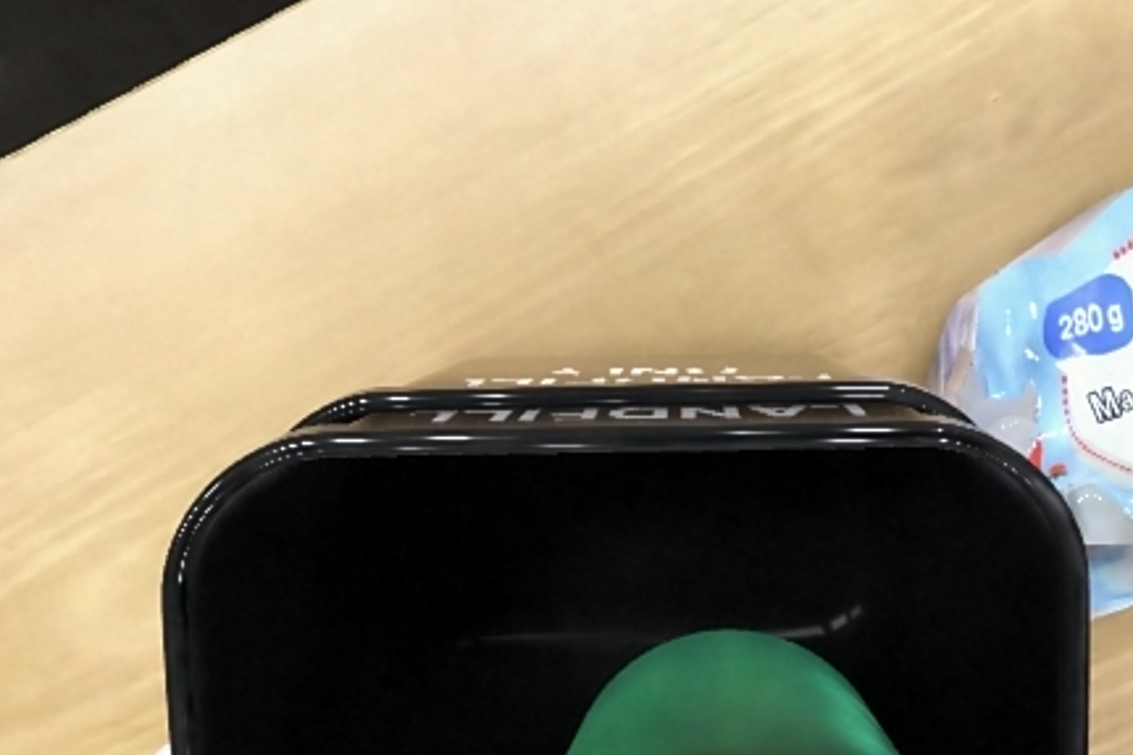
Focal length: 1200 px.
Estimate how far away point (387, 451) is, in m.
0.243
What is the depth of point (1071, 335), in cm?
37.6
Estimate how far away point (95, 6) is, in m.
1.172
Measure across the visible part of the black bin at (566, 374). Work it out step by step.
True span ~ 14.0 cm
Edges: (349, 392), (922, 388)
Span in pixels = sqrt((922 - 349)**2 + (392 - 388)**2) = 573 px
